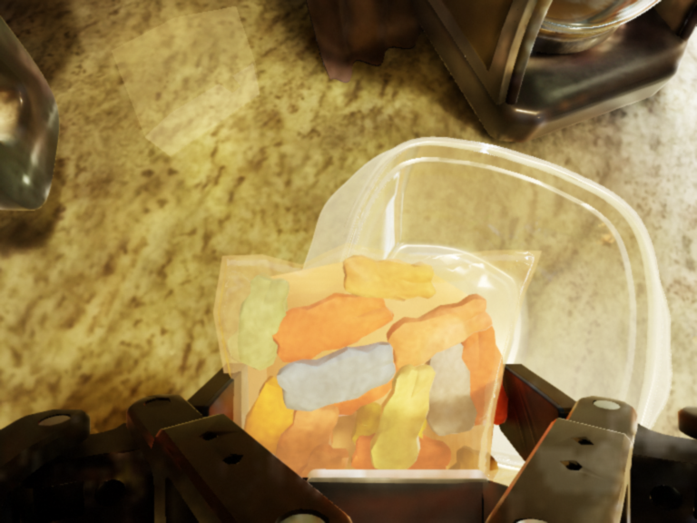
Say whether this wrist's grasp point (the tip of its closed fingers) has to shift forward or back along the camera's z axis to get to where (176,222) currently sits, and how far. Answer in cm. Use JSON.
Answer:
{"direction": "forward", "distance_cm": 14.5}

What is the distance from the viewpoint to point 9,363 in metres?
0.25

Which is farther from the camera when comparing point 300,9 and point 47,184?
point 300,9

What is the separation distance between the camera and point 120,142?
0.30 metres

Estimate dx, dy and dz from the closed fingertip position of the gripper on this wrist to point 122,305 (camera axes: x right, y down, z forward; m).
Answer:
(-0.155, -0.013, 0.125)

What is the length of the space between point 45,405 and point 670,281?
428 mm

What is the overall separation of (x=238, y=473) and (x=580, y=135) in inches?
14.71

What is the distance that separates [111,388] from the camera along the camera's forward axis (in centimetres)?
25.4

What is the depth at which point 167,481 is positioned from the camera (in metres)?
0.06

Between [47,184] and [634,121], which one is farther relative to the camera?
[634,121]

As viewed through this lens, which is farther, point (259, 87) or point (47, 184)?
point (259, 87)

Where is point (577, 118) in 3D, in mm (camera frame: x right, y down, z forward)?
(181, -113, 328)

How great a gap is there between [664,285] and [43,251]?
0.44 meters

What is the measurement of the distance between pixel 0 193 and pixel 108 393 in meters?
0.13

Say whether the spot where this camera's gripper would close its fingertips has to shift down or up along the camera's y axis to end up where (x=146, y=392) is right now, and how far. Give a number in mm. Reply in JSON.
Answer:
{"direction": "down", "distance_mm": 38}

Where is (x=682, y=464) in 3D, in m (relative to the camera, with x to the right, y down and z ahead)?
(0.064, 0.039, 0.079)

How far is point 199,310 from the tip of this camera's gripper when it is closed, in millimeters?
167

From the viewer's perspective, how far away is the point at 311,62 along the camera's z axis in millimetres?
341

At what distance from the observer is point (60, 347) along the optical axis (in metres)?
0.26

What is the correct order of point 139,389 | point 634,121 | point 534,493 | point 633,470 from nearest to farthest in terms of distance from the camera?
point 534,493, point 633,470, point 139,389, point 634,121

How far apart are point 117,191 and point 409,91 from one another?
23.6 cm

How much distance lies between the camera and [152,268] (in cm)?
27.9

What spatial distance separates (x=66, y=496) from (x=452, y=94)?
348 mm

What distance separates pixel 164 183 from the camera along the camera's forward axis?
0.978 ft

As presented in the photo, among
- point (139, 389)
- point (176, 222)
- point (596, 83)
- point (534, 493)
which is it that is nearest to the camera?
point (534, 493)

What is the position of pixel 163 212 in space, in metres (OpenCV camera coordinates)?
(-0.130, -0.034, 0.291)

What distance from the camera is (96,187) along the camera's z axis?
293 millimetres
